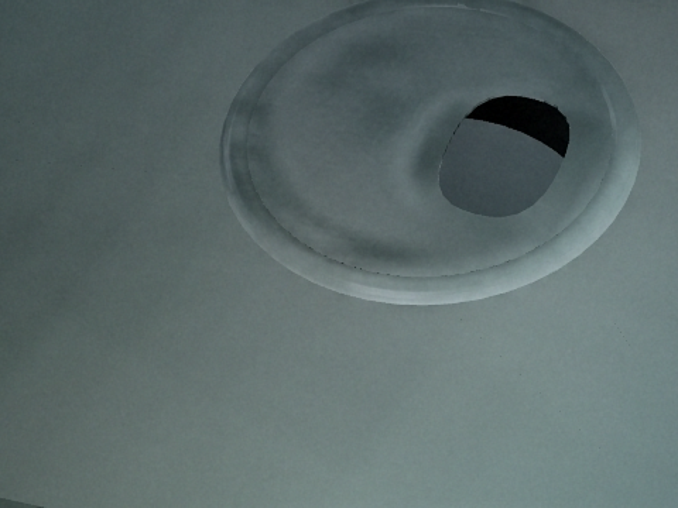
Operator: Is the point at column 366, row 370 less than 0.4 m out from the lens? Answer in JSON.
Robot: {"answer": false}
Operator: Estimate the distance from the camera to the grey grommet cap at pixel column 328, row 115. Measure in m. A rough figure will do. Answer in JSON.
Robot: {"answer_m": 0.61}
Operator: The point at column 136, row 71 — depth in m? A rough figure will do. Answer in JSON.
Robot: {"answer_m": 0.62}
Operator: The point at column 554, row 356 is how far from the camera in m? A rough figure will do. Answer in JSON.
Robot: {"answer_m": 0.58}
Operator: Guess how far the point at column 215, row 20 is from the lens. Measure in m. A rough figure will do. Answer in JSON.
Robot: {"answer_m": 0.63}
Operator: What's the distance to the point at column 406, row 330 from the camera position in m? A rough figure will do. Answer in JSON.
Robot: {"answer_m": 0.58}
Operator: depth from camera for the point at column 657, row 261
Measure in m. A rough figure will do. Answer in JSON.
Robot: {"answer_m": 0.59}
Operator: Distance between the point at column 554, row 356 and the grey grommet cap at pixel column 328, row 115 please
Measure in m. A rough figure will do. Answer in JSON.
Robot: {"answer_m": 0.06}
